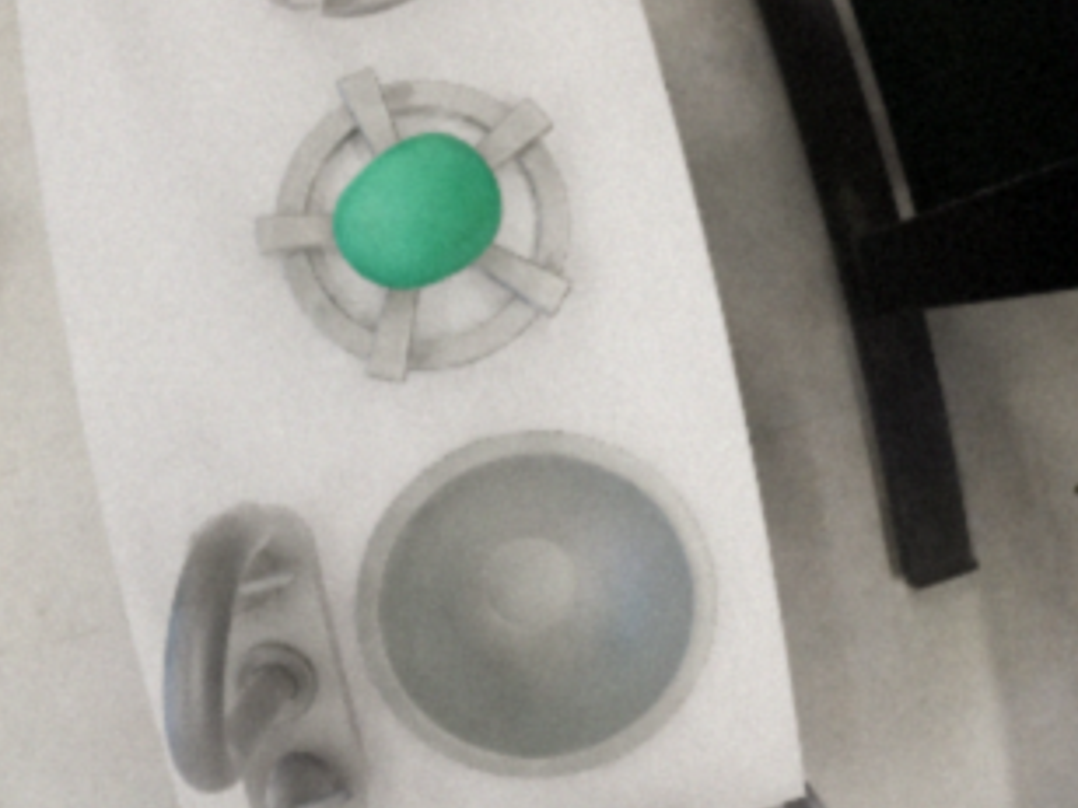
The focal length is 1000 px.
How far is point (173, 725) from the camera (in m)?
0.287
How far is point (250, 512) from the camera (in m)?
0.346
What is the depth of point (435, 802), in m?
0.443
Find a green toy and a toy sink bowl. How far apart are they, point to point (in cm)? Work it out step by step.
Green toy: at (421, 197), depth: about 37.3 cm
Toy sink bowl: at (467, 592), depth: about 50.0 cm
Gap across the image: about 18.3 cm
Depth gap = 50.0 - 37.3 = 12.7 cm
Total distance = sqrt(gap across the image^2 + depth gap^2) = sqrt(18.3^2 + 12.7^2) = 22.3 cm
